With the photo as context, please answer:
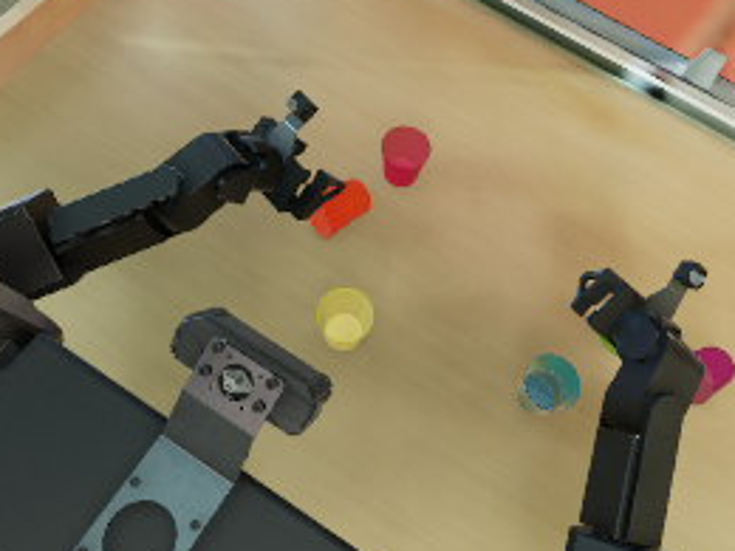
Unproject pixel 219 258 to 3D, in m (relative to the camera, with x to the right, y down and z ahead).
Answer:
(-0.220, -0.028, 1.103)

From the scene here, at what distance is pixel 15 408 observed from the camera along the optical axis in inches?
17.70

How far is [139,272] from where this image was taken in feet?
3.56

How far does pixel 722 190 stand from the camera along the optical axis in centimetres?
120.7

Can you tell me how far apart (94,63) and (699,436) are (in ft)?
3.64

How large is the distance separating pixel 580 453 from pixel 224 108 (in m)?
0.76

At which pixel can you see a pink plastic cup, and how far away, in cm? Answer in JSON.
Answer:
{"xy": [402, 162], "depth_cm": 118.3}

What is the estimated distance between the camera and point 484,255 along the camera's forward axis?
3.720 feet

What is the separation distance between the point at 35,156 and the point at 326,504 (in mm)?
684

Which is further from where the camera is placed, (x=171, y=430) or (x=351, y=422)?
(x=351, y=422)

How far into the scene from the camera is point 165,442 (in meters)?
0.45

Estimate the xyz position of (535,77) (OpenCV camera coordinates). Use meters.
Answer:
(0.301, -0.353, 1.265)

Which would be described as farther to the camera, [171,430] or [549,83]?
[549,83]

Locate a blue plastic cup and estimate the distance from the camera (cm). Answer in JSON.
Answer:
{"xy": [558, 377], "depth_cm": 103.2}

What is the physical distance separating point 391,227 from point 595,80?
0.48 meters

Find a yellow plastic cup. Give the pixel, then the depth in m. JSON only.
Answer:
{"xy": [351, 320], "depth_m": 1.082}

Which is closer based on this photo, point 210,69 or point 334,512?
point 334,512

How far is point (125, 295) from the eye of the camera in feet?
3.52

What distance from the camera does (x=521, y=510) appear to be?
1.00 m

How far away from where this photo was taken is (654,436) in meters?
0.74
